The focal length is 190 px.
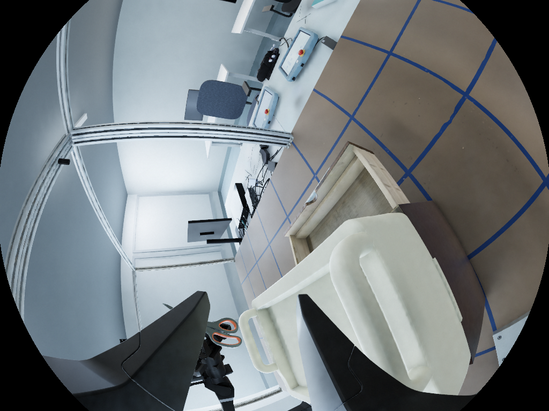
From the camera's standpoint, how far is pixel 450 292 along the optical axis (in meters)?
0.135

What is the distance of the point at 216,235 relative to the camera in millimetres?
1642

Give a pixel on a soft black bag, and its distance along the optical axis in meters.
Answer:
(262, 77), 1.076 meters

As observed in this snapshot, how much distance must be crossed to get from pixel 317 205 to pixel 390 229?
29.5cm

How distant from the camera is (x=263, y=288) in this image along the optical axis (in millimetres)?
1091

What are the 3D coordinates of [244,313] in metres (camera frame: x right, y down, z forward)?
(-0.064, 0.228, 0.353)

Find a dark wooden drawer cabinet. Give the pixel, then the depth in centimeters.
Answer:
(470, 291), 16.4 centimeters

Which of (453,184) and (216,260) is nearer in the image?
(453,184)

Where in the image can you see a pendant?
(260, 120)

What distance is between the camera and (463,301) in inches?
5.59

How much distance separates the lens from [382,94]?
0.386 meters

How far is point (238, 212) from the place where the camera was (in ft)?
4.847

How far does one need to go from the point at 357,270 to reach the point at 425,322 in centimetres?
8.9

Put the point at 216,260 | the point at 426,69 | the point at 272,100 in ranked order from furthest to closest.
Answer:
the point at 216,260, the point at 272,100, the point at 426,69

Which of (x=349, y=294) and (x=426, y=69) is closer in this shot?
(x=349, y=294)

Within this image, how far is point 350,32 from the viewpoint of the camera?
16.19 inches

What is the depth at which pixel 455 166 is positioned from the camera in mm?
256

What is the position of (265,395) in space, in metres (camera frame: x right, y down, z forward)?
(-0.068, 1.379, 0.893)

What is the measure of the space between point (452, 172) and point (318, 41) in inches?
31.78

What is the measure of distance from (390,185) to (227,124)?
56.8 centimetres

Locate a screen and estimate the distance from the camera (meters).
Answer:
(207, 234), 1.470 meters
